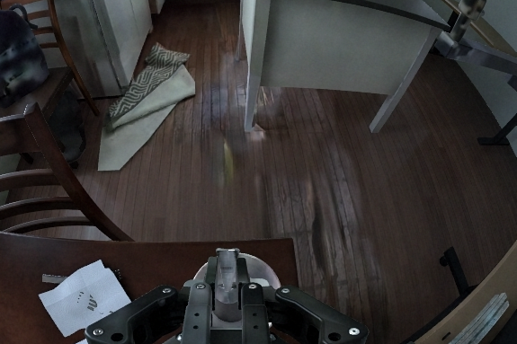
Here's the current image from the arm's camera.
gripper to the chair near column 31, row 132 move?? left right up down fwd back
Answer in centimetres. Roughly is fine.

left 35, then up 11, then forward 21

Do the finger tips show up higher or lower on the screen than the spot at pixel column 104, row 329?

higher

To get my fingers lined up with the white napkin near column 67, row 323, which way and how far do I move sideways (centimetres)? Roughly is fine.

left 29

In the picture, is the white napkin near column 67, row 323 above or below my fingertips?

below

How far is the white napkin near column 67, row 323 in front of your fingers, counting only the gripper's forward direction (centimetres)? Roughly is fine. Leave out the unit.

14

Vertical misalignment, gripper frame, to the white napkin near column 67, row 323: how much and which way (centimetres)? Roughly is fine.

down 23

